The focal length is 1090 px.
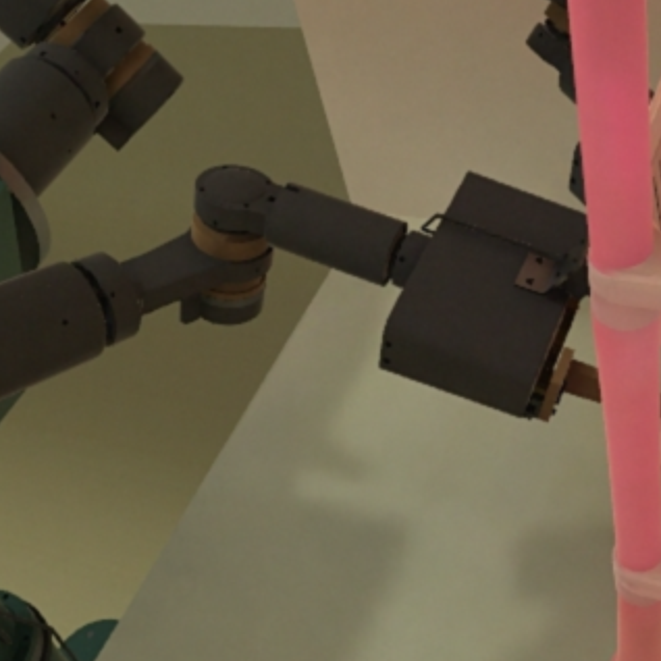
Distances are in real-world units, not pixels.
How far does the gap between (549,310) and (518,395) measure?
53 mm

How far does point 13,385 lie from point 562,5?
465mm

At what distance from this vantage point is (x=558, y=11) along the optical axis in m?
0.796

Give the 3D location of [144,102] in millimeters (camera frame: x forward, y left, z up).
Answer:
(960, 163, 200)

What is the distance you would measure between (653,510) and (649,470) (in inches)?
1.46

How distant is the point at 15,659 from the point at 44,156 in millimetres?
496

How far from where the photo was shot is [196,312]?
2.374ft

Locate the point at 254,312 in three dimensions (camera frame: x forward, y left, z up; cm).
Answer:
(73.2, 5.1, 1.2)

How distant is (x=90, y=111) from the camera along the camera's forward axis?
919mm

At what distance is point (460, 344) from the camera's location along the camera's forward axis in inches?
23.47

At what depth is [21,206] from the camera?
817 millimetres

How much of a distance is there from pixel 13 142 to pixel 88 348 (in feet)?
0.973

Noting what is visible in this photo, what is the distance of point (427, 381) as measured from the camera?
24.53 inches

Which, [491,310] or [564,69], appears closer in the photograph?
[491,310]

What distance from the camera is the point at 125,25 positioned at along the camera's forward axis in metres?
0.954

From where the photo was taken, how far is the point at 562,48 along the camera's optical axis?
0.798 m

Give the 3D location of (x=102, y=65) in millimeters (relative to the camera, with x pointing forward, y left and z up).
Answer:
(942, 196, 228)

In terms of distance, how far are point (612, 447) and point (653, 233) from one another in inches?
5.27

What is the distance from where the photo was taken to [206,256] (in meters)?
0.691
